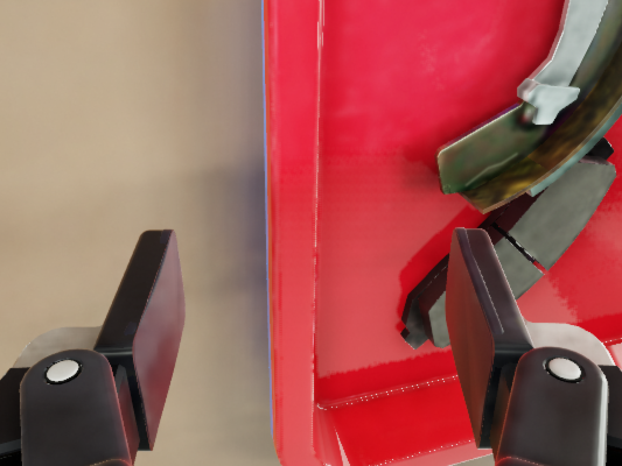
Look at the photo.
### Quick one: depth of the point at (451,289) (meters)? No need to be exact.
0.13

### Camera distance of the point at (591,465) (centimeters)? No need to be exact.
7

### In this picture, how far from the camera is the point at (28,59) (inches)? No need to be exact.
8

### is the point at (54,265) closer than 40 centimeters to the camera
yes

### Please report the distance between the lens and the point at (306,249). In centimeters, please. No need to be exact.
22

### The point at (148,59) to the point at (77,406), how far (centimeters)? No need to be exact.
15

